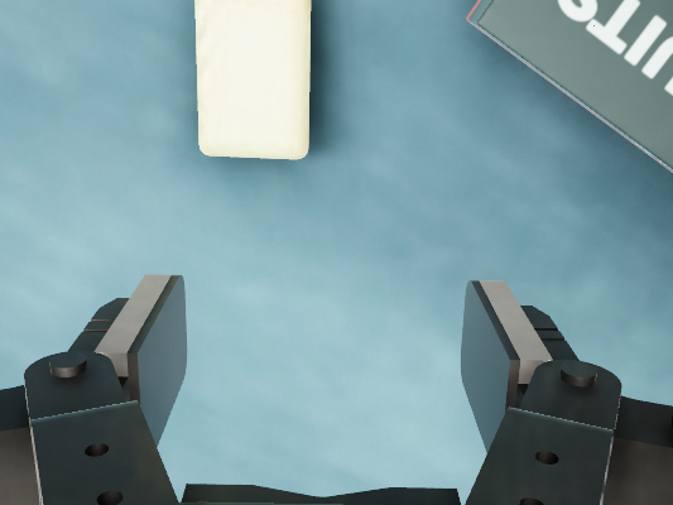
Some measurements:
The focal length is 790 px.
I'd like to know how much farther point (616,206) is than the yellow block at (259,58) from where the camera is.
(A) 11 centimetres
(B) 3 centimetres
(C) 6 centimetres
B
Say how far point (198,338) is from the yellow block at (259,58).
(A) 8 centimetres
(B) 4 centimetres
A
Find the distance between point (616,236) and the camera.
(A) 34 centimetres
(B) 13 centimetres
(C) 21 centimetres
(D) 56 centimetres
C
